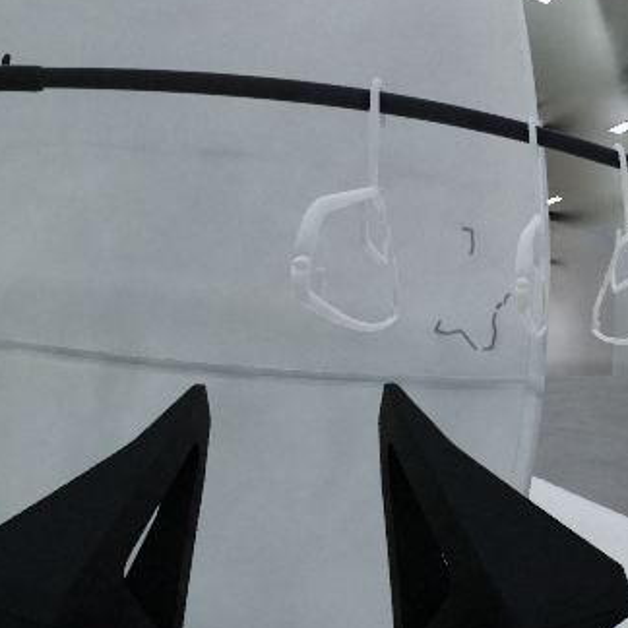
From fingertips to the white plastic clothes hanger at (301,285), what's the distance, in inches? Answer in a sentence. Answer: The white plastic clothes hanger at (301,285) is located 2.3 in from the end effector's fingertips.
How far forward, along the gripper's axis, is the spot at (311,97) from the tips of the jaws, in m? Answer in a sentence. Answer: Measured along the approach axis, the fingertips are short of the spot at (311,97) by 0.297 m.
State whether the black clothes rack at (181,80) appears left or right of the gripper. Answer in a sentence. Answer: In the photo, the black clothes rack at (181,80) is found to the left of the gripper.
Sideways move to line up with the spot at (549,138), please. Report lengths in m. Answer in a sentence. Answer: Lining my fingers up with the spot at (549,138) takes a sideways move of 0.226 m right.
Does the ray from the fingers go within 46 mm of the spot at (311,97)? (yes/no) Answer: yes
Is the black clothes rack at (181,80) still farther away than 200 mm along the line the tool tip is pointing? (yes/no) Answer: yes
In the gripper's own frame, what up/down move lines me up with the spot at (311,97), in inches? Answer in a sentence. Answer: The gripper's vertical error to the spot at (311,97), expressed in its own frame, is 1.2 in up.
